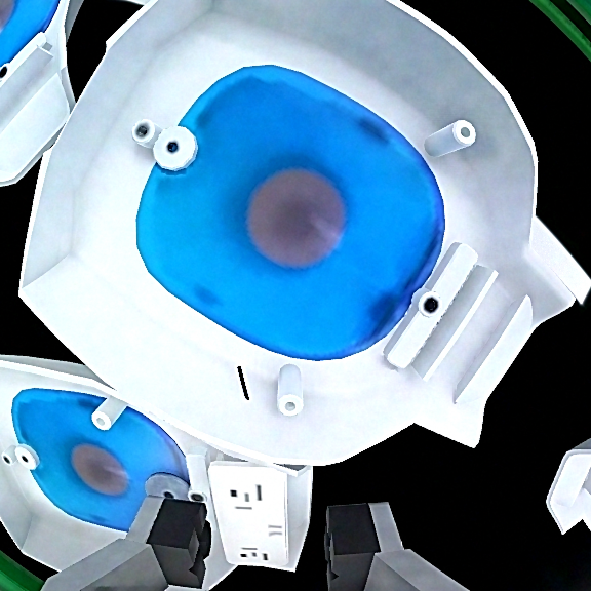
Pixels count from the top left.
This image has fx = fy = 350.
Query: How do I reposition the tool tip sideways and up or down so it's aimed at the conveyor belt located at (x=558, y=15)?
Result: Right 9.2 cm and up 14.6 cm.
Query: For alignment with the point at (x=185, y=86), how much vertical motion in the tool frame does the gripper need?
Result: Up 10.3 cm.
Query: can u tell if the point at (x=354, y=117) is left or right of gripper
Result: Right.
